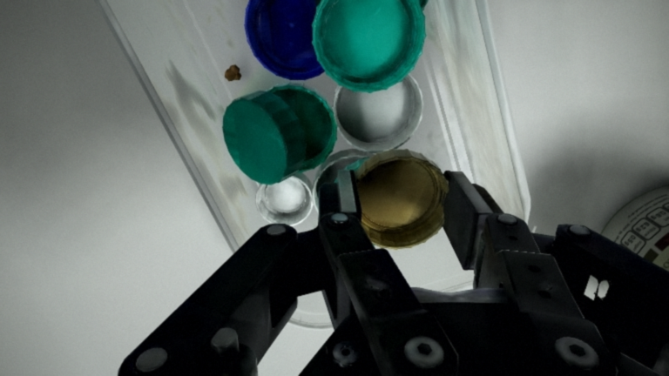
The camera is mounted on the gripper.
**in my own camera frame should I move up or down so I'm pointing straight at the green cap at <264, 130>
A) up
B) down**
A

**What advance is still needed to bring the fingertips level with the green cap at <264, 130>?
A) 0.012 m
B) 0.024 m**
A

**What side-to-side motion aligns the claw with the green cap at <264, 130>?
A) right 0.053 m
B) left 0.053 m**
B

